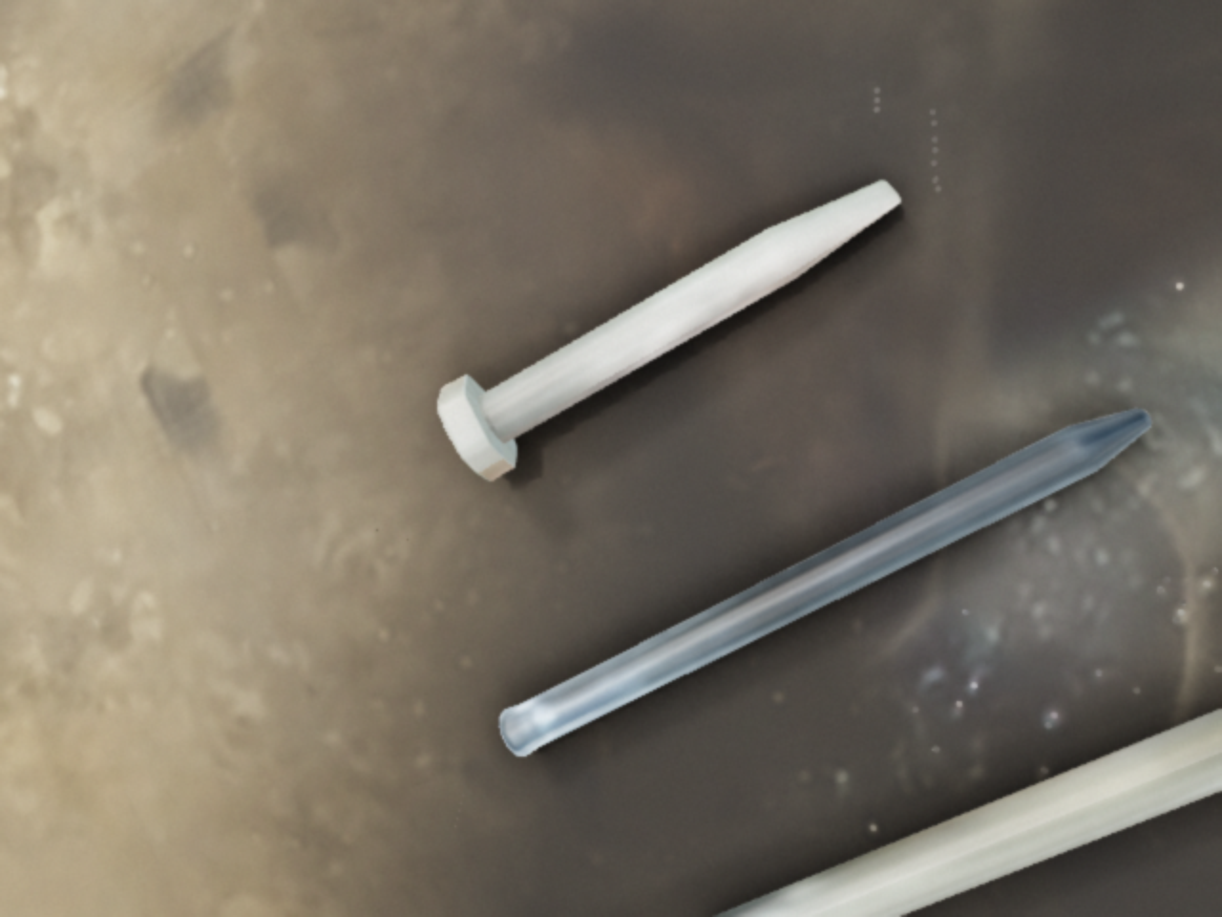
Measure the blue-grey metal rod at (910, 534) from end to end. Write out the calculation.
True span ≈ 21.5 cm
Opposite edges: (502, 739), (1149, 415)
Span in pixels = √((1149 - 502)² + (739 - 415)²) = 724 px
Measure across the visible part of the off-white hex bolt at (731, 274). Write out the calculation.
True span ≈ 15.5 cm
Opposite edges: (452, 442), (887, 181)
Span in pixels = √((887 - 452)² + (442 - 181)²) = 507 px
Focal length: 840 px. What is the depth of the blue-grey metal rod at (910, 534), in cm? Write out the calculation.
Depth = focal length · true span / span in pixels = 840 · 21.5 / 724 = 24.9 cm
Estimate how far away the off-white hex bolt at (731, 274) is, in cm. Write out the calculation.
Depth = focal length · true span / span in pixels = 840 · 15.5 / 507 = 25.7 cm
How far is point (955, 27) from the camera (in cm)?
25.7
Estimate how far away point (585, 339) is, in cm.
26.4
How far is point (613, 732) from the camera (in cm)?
28.0
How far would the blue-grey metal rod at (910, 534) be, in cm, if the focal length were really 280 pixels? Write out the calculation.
Depth = focal length · true span / span in pixels = 280 · 21.5 / 724 = 8.3 cm
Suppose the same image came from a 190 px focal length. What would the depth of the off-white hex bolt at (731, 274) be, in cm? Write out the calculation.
Depth = focal length · true span / span in pixels = 190 · 15.5 / 507 = 5.8 cm
